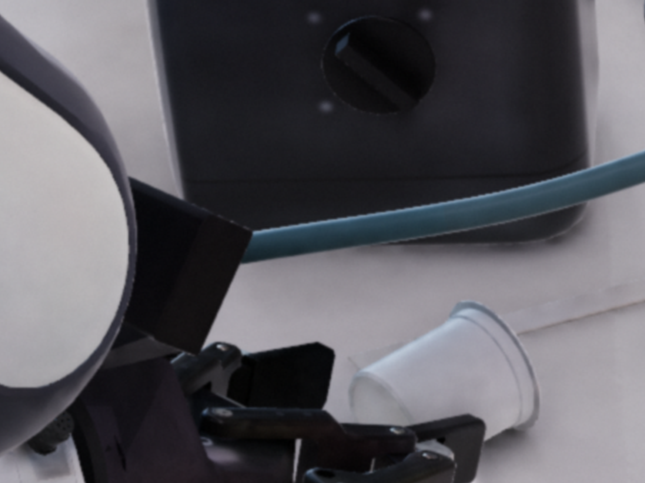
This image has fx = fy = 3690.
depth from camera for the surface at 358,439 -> around 107.9 cm
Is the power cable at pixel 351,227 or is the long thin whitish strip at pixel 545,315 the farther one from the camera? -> the long thin whitish strip
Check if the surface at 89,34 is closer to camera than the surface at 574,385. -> nope
